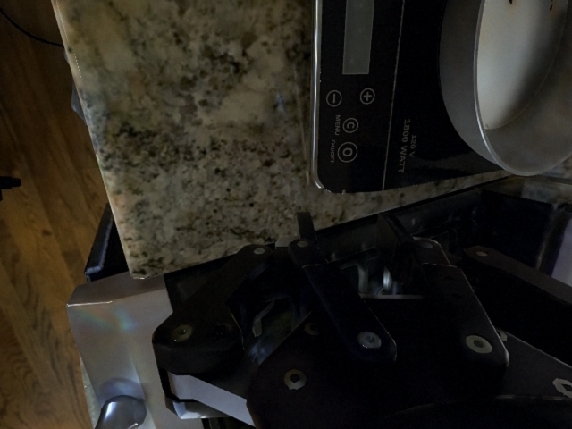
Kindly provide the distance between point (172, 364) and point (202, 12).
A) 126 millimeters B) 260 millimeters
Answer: B
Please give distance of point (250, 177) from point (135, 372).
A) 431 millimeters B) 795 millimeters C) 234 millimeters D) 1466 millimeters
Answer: C
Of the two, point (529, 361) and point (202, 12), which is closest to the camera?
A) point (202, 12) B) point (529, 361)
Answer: B
